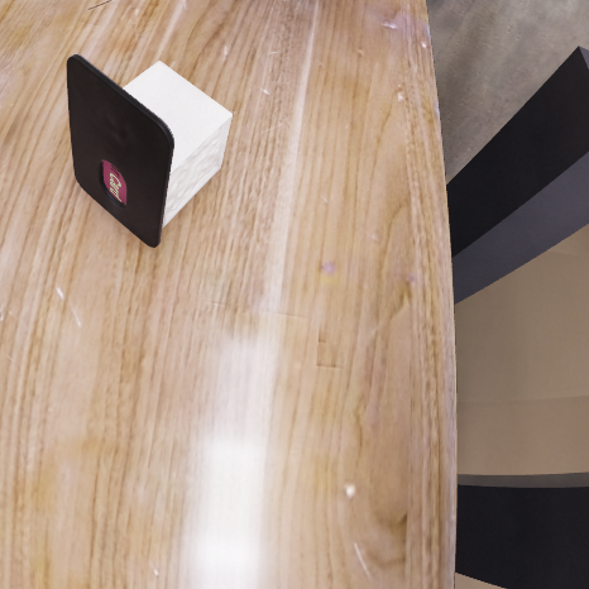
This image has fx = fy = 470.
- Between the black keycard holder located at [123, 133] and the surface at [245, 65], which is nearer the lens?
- The black keycard holder located at [123, 133]
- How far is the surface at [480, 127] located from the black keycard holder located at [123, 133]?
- About 1255 millimeters
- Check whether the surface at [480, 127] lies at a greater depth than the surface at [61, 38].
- Yes
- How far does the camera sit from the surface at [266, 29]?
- About 315 millimeters
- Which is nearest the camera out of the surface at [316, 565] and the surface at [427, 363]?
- The surface at [316, 565]
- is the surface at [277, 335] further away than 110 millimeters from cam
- Yes
